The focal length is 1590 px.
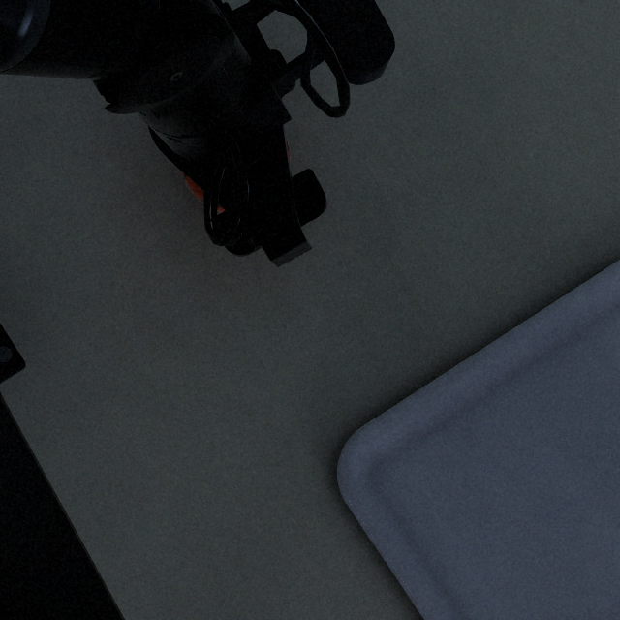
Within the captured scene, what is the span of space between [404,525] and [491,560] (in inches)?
1.97

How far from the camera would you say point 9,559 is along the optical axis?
61.17 inches

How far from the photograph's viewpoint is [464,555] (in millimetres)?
841

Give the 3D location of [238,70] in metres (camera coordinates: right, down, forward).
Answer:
(-0.031, -0.105, 0.694)

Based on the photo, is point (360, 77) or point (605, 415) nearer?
point (360, 77)

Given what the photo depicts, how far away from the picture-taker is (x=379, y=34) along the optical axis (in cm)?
72.8

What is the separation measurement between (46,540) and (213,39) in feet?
3.370

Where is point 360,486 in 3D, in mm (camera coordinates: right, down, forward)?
(27, 93, 837)

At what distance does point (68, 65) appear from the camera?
0.577 metres

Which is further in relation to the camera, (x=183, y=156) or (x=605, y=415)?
(x=605, y=415)

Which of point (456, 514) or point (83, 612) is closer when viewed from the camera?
point (456, 514)

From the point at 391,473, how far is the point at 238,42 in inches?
10.43

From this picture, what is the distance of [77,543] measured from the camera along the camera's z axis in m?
1.565

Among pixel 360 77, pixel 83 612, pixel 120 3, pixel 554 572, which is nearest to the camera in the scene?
pixel 120 3

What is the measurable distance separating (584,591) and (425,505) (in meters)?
0.096

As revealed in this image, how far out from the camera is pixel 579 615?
2.754ft

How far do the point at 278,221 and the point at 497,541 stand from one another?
8.61 inches

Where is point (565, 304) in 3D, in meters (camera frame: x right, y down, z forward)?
(0.141, -0.003, 0.876)

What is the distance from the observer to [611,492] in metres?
0.861

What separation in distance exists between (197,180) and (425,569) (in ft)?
0.787

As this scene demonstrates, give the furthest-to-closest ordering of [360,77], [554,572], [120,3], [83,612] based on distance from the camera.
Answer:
[83,612], [554,572], [360,77], [120,3]

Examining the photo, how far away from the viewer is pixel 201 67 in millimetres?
632

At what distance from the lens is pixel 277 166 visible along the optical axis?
76.7 cm
